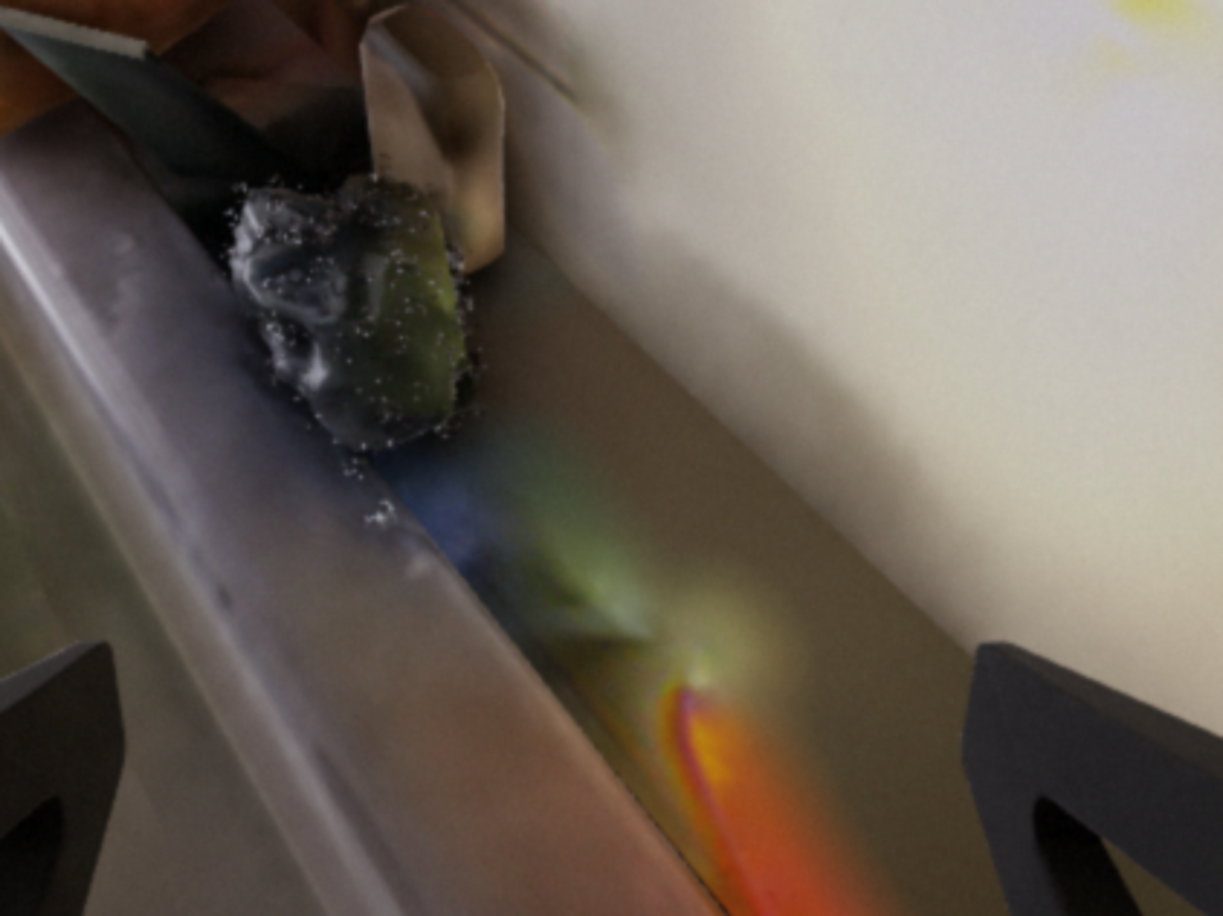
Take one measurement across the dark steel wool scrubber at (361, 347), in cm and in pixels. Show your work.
Actual size ≈ 5.4 cm
Endpoints: (334, 194), (380, 448)
Apparent size = sqrt((380 - 334)^2 + (448 - 194)^2) = 258 px
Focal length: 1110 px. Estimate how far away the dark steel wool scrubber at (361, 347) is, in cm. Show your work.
Depth = focal length * actual size / apparent size = 1110 * 5.4 / 258 = 23.2 cm
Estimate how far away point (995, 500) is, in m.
0.185
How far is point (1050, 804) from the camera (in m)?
0.096
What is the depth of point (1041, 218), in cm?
15.1
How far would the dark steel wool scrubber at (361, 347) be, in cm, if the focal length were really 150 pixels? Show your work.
Depth = focal length * actual size / apparent size = 150 * 5.4 / 258 = 3.1 cm
